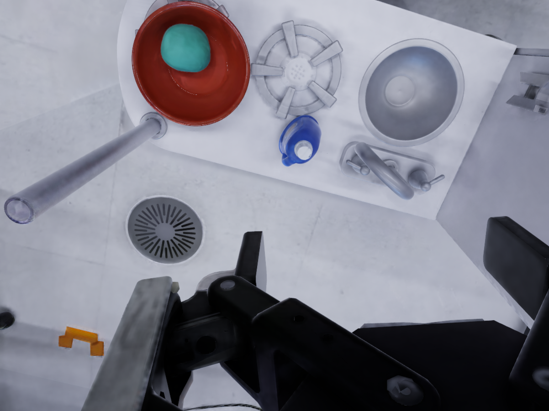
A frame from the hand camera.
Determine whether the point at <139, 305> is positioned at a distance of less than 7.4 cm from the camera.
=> no
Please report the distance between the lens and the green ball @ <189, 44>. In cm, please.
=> 52.6 cm
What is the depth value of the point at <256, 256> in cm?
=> 13.4 cm
